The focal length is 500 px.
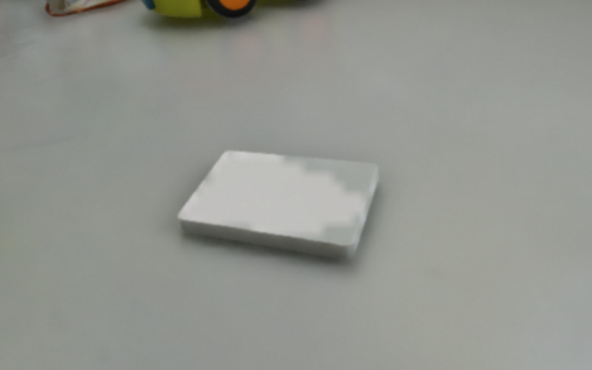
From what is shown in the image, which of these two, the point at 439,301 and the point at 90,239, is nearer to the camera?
the point at 439,301

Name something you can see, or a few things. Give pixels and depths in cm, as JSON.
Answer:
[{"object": "white rectangular tile", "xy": [264, 186], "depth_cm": 13.9}]

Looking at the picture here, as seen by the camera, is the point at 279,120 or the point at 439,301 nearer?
the point at 439,301

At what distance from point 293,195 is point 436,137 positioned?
5.4 cm

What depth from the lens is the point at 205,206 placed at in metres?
0.136

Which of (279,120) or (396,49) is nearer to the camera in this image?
(279,120)

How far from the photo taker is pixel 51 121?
0.205 metres

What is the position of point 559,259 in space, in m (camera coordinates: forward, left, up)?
(0.111, -0.059, -0.017)

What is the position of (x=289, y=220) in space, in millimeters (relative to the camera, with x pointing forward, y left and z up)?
(126, 2, -9)

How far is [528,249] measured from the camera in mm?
115

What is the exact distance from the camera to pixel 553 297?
0.103 meters

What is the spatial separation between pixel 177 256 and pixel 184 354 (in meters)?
0.030

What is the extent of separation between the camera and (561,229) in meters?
0.118

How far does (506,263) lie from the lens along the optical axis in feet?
0.369

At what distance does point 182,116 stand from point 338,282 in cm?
10.6

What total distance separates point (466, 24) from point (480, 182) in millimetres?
121

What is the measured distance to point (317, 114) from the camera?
0.590 feet

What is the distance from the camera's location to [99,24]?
0.307 meters
